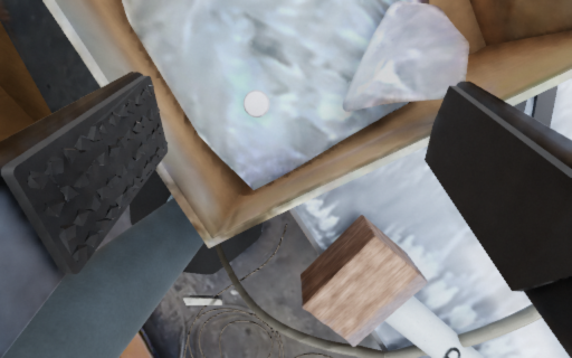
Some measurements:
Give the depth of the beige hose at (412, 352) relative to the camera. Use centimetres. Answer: 30 cm.
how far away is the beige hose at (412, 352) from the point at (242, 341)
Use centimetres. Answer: That's roughly 110 cm.
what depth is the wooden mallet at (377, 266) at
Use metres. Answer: 0.24 m.
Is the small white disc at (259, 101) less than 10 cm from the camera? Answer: no
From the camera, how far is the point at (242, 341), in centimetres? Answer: Roughly 123 cm.
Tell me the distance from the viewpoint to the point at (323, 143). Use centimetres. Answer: About 20 cm.
